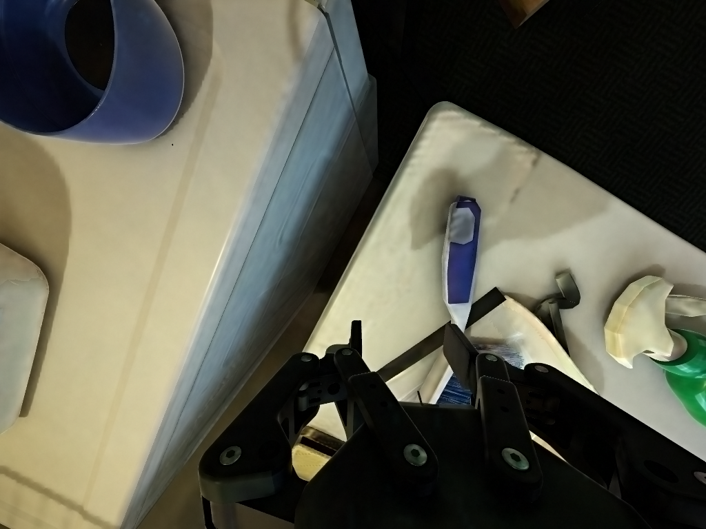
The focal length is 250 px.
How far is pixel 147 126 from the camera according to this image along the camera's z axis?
0.156 m

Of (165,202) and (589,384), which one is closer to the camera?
(165,202)

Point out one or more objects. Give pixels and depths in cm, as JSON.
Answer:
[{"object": "long thin black rod", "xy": [553, 303], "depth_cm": 25.0}]

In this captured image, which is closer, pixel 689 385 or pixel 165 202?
pixel 165 202

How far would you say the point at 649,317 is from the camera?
0.227 meters

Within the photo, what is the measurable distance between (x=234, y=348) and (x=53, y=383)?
174 mm

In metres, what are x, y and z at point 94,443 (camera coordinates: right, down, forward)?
(-0.276, 0.191, 0.265)

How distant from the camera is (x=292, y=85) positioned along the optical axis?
0.160 metres

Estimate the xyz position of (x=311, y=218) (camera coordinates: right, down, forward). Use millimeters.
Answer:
(-67, -75, 407)

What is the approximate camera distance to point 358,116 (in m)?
0.344

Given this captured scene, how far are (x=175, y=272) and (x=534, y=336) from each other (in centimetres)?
34.1

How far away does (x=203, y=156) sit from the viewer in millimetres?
176

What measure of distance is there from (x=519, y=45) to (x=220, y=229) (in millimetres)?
1344

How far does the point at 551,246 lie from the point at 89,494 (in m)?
0.573

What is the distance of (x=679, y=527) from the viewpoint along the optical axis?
0.061m

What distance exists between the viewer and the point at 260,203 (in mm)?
198

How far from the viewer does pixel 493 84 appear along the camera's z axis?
3.263 feet

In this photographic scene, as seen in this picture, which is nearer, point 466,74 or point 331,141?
point 331,141
